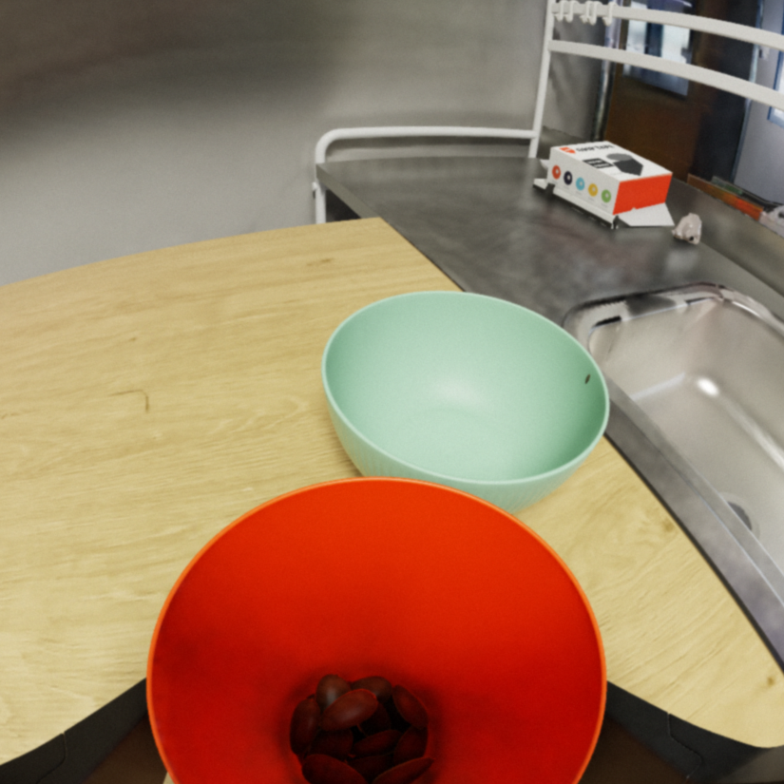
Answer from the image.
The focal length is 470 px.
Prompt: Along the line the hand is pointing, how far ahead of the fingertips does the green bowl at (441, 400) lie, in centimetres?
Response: The green bowl at (441, 400): 21.1 cm.

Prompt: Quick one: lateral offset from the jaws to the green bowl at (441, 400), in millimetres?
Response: Probably 60 mm right.

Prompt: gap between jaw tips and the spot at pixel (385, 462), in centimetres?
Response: Approximately 10.2 cm.

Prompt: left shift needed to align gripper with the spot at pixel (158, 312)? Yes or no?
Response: yes

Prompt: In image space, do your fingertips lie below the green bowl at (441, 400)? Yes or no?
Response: Yes.

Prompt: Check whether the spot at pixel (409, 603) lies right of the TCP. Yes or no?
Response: yes

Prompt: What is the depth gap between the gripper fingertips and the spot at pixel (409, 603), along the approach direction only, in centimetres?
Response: 3.7 cm.

